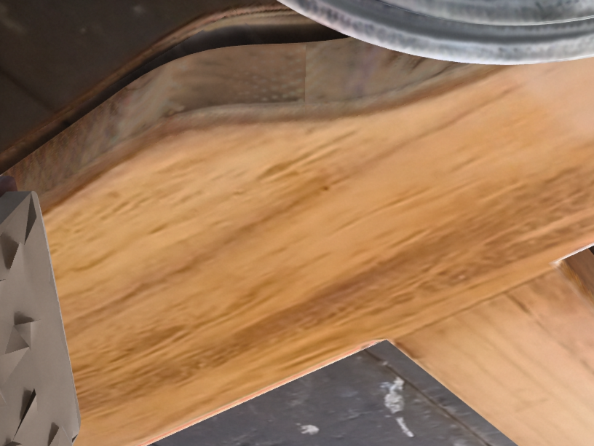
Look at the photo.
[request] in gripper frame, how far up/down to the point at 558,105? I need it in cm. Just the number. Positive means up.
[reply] -3.2
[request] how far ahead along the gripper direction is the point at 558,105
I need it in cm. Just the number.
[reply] 17.2
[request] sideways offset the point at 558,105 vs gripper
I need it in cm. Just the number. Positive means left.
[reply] -5.4
